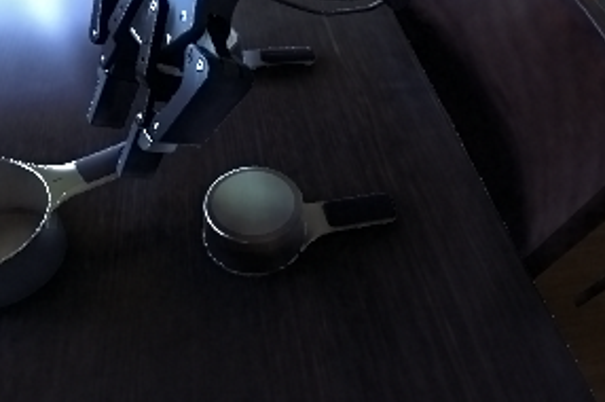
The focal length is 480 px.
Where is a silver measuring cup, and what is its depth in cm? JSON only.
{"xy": [263, 216], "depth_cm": 30.7}
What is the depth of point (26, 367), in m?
0.266
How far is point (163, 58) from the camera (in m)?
0.249
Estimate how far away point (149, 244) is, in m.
0.324
